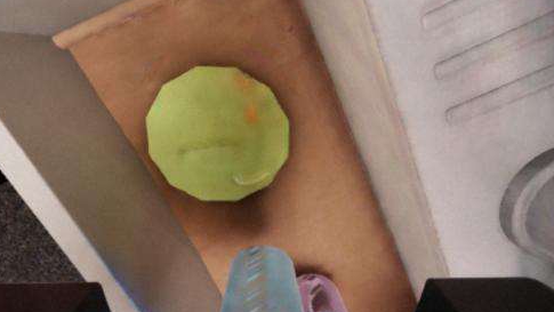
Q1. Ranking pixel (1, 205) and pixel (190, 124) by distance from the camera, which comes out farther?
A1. Pixel (1, 205) lies farther out.

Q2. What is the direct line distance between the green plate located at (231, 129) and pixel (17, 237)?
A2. Best guess: 840 mm.

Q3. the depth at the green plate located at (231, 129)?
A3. Approximately 196 mm.

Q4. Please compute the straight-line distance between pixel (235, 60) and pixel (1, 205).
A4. I'd say 830 mm.

